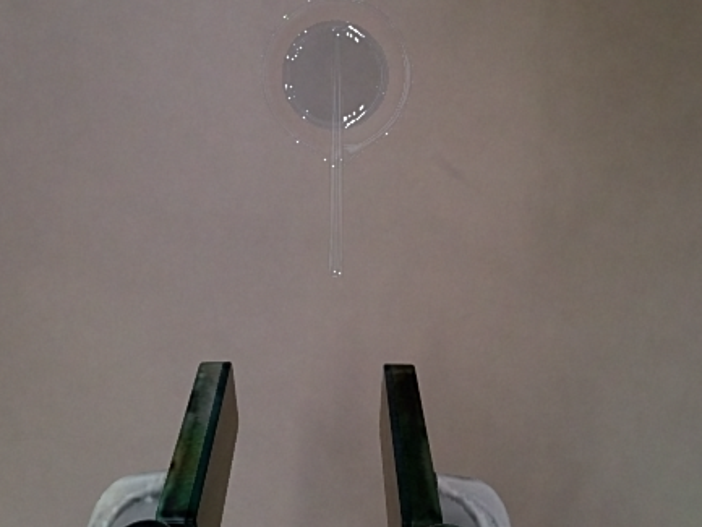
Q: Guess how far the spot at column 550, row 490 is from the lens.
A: The spot at column 550, row 490 sits about 35.5 cm away.
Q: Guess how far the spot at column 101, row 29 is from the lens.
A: The spot at column 101, row 29 sits about 25.6 cm away.
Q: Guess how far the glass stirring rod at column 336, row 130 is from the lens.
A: The glass stirring rod at column 336, row 130 sits about 21.4 cm away.
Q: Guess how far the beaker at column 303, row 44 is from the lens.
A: The beaker at column 303, row 44 sits about 23.5 cm away.
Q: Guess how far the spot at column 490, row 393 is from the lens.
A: The spot at column 490, row 393 sits about 33.1 cm away.
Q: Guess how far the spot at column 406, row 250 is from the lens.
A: The spot at column 406, row 250 sits about 30.0 cm away.
